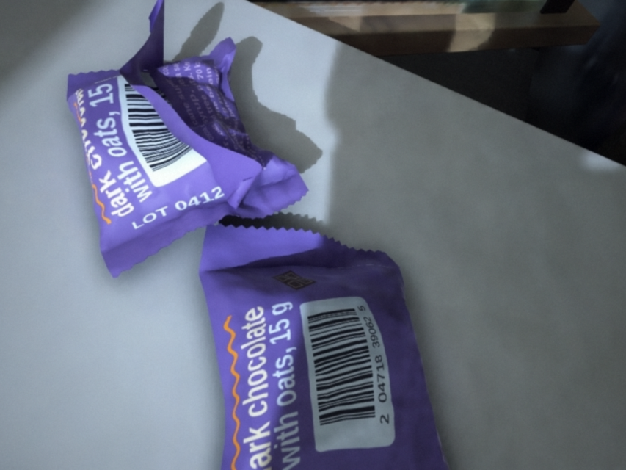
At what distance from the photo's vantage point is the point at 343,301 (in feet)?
0.344

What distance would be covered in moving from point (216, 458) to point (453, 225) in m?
0.091

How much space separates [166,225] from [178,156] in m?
0.016

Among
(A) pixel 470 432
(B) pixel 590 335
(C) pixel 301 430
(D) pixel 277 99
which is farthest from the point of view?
(D) pixel 277 99

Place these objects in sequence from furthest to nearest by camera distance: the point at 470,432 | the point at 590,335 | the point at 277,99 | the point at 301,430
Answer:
1. the point at 277,99
2. the point at 590,335
3. the point at 470,432
4. the point at 301,430

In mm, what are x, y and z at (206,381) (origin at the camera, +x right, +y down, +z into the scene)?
(-23, 31, 108)

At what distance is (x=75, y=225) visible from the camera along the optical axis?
12.2cm

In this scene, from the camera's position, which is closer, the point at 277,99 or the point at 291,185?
the point at 291,185

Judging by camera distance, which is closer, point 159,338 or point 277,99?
point 159,338

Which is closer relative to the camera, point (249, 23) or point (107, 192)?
point (107, 192)

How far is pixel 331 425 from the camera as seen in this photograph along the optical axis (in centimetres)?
9.2

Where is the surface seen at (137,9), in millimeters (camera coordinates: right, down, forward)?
(-59, -76, 173)

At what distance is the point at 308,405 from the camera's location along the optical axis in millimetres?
94

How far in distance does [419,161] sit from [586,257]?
0.058m

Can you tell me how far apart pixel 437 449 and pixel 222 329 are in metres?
0.049

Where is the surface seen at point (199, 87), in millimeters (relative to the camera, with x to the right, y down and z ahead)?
(-29, -38, 132)

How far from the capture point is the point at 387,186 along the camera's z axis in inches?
5.97

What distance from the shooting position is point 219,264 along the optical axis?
0.119m

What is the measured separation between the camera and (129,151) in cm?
11.7

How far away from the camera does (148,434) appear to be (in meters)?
0.100

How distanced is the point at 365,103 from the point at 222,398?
108 mm

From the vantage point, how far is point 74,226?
122 mm

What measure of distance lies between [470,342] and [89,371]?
0.088 metres
